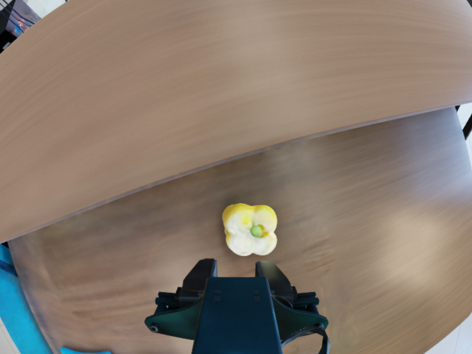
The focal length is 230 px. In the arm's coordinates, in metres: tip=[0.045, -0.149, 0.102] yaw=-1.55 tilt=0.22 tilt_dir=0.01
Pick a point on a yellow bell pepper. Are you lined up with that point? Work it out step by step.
Yellow bell pepper: at (240, 227)
Spot straight below the gripper: (236, 248)
Error right in the image ≈ 0.004 m
Error up in the image ≈ 0.030 m
Image right, in the arm's axes = (cos(yaw), sin(yaw)) = (cos(-1.55), sin(-1.55)) = (0.021, -1.000)
Image up, in the arm's axes = (-sin(yaw), cos(yaw)) = (1.000, 0.021)
Move = error right * image right + error up * image up = 0.004 * (0.021, -1.000) + 0.030 * (1.000, 0.021) = (0.030, -0.003) m
Target = tip + move = (0.045, -0.149) + (0.030, -0.003) = (0.075, -0.152) m
Distance to move = sqrt(0.030^2 + (-0.003)^2) = 0.030 m
Lined up (within 0.02 m)? 0.030 >= 0.02, so no
